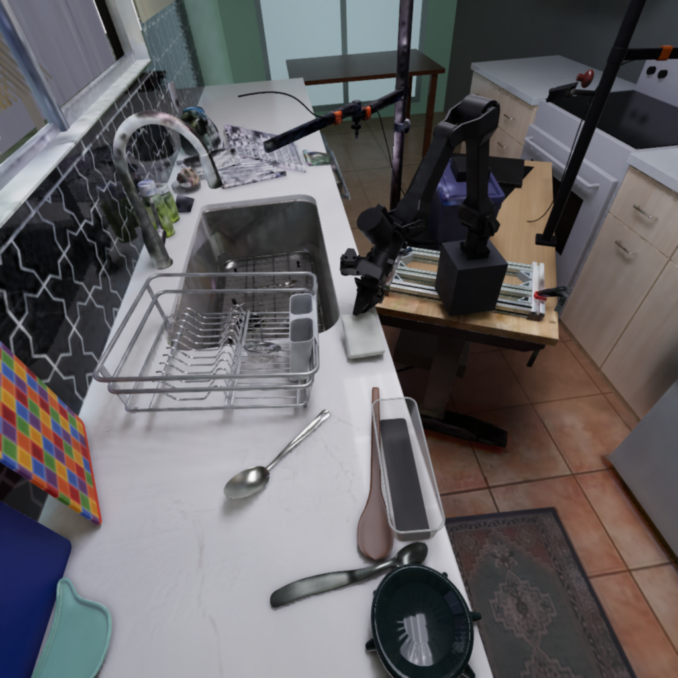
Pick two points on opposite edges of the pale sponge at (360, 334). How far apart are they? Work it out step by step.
Actual size ≈ 7.7 cm
Edge pixels: (345, 337), (379, 331)
Size in the image = √((379 - 345)² + (337 - 331)²) = 35 px
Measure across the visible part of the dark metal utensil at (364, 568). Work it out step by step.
Actual size ≈ 23.1 cm
Edge pixels: (270, 597), (427, 550)
Size in the image = √((427 - 270)² + (597 - 550)²) = 164 px
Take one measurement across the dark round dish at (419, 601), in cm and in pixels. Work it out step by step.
Actual size ≈ 12.5 cm
Edge pixels: (370, 617), (473, 628)
Size in the image = √((473 - 370)² + (628 - 617)²) = 104 px
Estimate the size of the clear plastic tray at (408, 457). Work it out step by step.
Actual size ≈ 23.4 cm
Edge pixels: (398, 397), (419, 540)
Size in the image = √((419 - 398)² + (540 - 397)²) = 145 px
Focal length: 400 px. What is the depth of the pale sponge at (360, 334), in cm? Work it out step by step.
Depth = focal length × actual size / size in the image = 400 × 7.7 / 35 = 88.0 cm
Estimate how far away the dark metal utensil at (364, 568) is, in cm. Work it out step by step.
Depth = focal length × actual size / size in the image = 400 × 23.1 / 164 = 56.3 cm
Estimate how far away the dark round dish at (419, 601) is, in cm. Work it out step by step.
Depth = focal length × actual size / size in the image = 400 × 12.5 / 104 = 48.1 cm
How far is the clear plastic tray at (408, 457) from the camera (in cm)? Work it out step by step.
Depth = focal length × actual size / size in the image = 400 × 23.4 / 145 = 64.6 cm
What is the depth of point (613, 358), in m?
1.813
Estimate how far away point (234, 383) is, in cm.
78.3
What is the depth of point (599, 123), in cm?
179.2
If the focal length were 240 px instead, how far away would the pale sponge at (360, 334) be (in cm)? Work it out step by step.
Depth = focal length × actual size / size in the image = 240 × 7.7 / 35 = 52.8 cm
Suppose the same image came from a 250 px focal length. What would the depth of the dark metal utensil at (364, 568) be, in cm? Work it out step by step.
Depth = focal length × actual size / size in the image = 250 × 23.1 / 164 = 35.2 cm
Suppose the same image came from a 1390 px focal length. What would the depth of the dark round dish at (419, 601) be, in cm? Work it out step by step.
Depth = focal length × actual size / size in the image = 1390 × 12.5 / 104 = 167.1 cm
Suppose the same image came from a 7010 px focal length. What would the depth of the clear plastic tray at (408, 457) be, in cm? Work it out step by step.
Depth = focal length × actual size / size in the image = 7010 × 23.4 / 145 = 1131.3 cm
